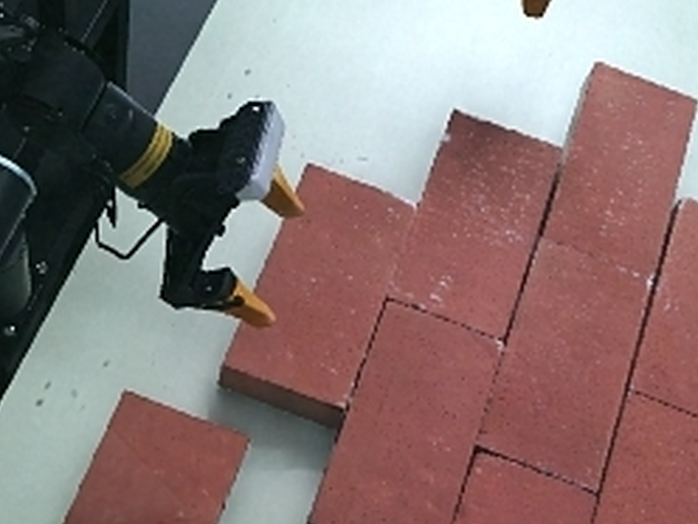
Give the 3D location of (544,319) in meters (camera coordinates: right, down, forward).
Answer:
(0.187, 0.055, 1.288)

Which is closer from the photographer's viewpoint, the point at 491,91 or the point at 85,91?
the point at 85,91

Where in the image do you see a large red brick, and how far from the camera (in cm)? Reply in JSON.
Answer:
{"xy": [311, 260], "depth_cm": 127.5}

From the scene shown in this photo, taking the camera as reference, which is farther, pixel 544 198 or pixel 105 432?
pixel 544 198

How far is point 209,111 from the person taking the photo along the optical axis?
139.5cm

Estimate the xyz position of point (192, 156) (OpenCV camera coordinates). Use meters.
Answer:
(-0.113, -0.076, 0.974)

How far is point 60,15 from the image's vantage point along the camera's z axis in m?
1.321

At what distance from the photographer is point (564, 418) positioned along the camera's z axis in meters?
1.241

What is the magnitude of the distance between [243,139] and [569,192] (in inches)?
20.12

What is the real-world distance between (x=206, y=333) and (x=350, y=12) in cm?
42.5

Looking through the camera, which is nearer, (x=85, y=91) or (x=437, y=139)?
(x=85, y=91)

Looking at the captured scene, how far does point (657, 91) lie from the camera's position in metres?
1.447

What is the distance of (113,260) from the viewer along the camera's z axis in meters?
1.294

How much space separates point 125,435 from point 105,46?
2.344 feet

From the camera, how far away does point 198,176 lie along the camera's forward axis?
0.944 meters

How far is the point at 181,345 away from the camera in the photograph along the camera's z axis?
1.264 meters

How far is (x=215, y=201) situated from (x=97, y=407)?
0.322m

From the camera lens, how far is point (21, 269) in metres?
1.158
